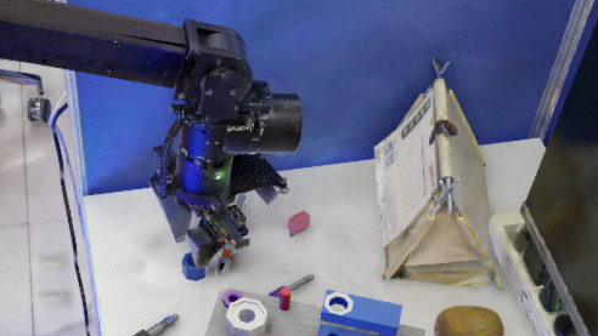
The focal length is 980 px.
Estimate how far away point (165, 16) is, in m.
1.034
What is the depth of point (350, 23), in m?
1.086
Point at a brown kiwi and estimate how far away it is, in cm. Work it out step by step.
Position in the image: (481, 324)
Edges: (433, 331), (504, 331)
Size in pixels = 504 - 433 = 71 px
Physical size ≈ 7.2 cm
Distance from the camera = focal length × physical size / size in pixels = 980 × 7.2 / 71 = 99.4 cm
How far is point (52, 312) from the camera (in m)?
2.017
